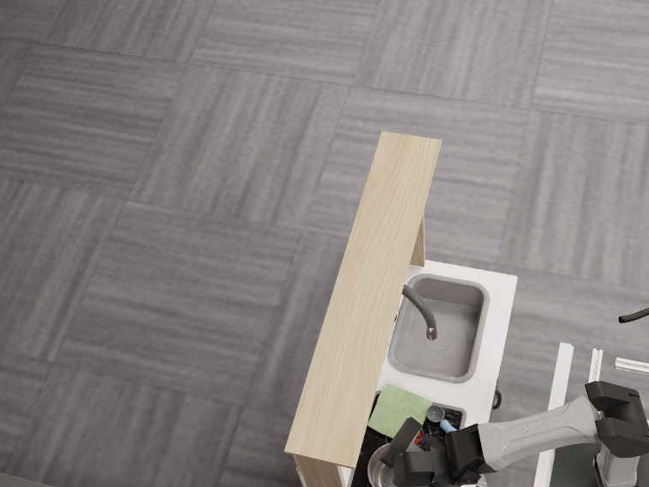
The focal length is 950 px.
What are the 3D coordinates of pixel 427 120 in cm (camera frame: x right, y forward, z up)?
(34.2, 317.6, 41.0)

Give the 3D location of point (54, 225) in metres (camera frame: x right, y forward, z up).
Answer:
(-0.886, 3.099, 0.058)

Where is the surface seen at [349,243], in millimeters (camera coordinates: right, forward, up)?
(43, 1666, 1)

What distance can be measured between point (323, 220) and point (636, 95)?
111.3 centimetres

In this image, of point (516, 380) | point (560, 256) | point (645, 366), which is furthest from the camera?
point (560, 256)

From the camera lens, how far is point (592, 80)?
3194mm

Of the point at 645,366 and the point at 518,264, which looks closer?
the point at 645,366

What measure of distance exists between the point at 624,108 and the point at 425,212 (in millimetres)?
752

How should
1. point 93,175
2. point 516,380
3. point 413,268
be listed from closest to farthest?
1. point 413,268
2. point 516,380
3. point 93,175

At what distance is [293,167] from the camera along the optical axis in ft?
10.260

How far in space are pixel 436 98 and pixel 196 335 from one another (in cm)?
114.8

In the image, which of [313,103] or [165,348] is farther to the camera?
[313,103]

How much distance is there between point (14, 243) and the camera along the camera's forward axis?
3.076 meters

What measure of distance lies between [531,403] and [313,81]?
54.10 inches

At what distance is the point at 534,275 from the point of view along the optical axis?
9.249ft

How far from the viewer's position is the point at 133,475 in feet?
8.553

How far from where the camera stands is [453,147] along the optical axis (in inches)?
122.20

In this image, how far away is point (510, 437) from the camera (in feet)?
4.829

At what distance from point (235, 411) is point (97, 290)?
624 millimetres

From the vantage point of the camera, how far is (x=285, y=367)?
273.8 cm

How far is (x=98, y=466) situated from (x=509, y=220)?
55.89 inches

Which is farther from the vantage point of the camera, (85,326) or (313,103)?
(313,103)

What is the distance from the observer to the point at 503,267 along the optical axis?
2.845 meters
